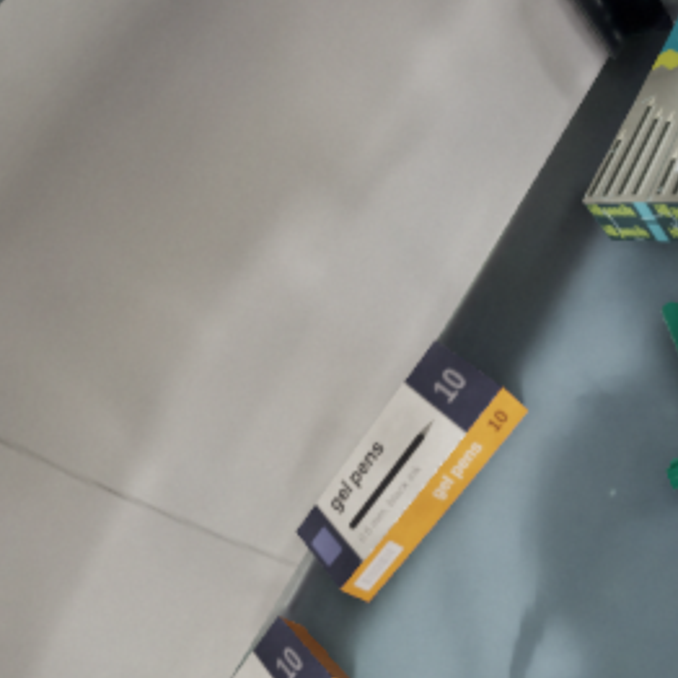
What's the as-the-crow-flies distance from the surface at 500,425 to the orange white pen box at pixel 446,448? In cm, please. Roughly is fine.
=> 4
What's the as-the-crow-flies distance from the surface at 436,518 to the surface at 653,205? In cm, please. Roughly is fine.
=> 23
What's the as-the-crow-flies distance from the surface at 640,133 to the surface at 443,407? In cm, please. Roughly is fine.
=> 22
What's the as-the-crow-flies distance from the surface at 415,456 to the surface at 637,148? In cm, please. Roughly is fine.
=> 24
